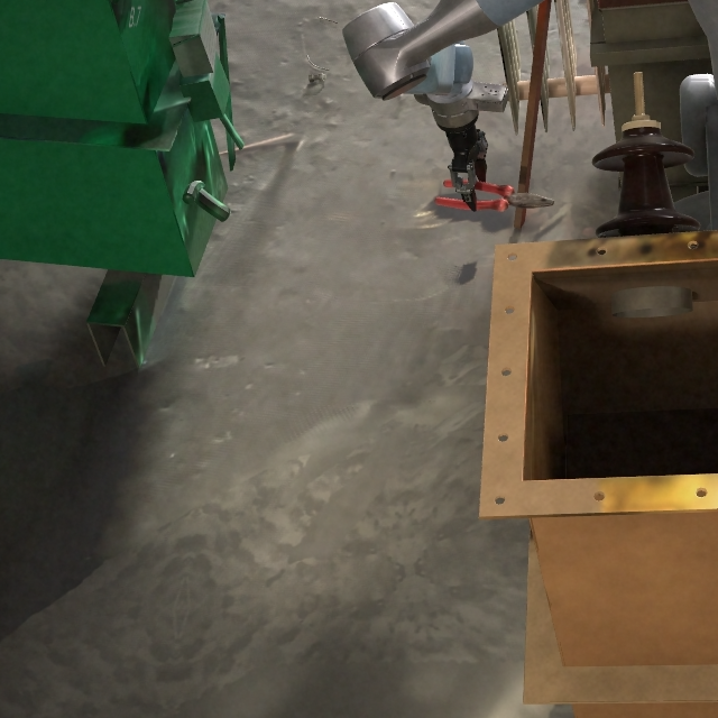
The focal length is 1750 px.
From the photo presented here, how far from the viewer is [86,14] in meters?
2.63

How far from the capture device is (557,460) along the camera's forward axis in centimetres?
217.0

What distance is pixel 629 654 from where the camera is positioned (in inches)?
82.92

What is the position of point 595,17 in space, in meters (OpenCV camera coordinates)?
(0.387, -0.559, 2.873)

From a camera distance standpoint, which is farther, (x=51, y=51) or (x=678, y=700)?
(x=51, y=51)

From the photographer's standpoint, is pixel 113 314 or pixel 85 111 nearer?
pixel 85 111

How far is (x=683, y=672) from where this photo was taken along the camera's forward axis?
6.916 feet

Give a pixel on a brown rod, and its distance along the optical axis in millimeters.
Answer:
(533, 107), 2932 millimeters

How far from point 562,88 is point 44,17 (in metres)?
0.95

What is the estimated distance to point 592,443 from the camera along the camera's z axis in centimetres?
205.3

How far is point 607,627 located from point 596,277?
41.1 cm

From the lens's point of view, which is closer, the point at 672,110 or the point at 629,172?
the point at 629,172

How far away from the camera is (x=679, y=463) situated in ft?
6.60

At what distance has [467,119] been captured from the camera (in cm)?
276.8

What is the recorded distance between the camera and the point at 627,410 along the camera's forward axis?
88.42 inches

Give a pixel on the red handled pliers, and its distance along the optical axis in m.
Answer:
(542, 202), 2.897 m

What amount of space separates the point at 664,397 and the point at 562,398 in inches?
5.11

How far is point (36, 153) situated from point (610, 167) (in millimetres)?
1116

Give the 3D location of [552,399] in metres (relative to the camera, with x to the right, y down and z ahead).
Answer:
(0.238, 0.050, 2.156)
